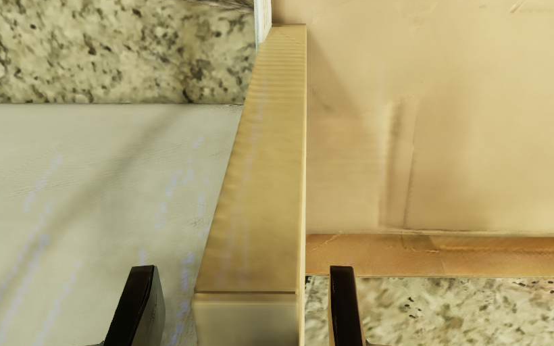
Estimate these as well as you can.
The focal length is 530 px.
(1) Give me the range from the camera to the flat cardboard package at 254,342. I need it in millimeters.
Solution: 133 millimeters
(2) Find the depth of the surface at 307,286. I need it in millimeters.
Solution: 441 millimeters
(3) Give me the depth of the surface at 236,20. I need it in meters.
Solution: 0.325 meters
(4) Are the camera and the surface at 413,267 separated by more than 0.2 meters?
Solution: Yes
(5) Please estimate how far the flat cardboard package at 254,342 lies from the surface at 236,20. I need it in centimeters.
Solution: 23.7 centimeters
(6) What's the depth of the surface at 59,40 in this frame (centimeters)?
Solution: 33.7 centimeters
